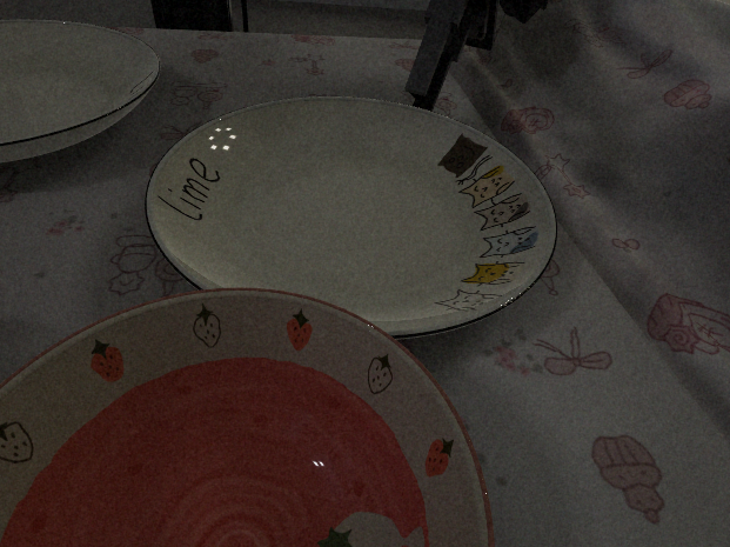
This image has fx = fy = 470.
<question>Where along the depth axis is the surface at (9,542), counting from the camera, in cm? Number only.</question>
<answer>11.5</answer>
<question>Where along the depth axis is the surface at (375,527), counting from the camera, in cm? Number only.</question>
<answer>13.9</answer>
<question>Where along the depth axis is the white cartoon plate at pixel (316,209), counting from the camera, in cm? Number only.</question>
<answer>26.7</answer>
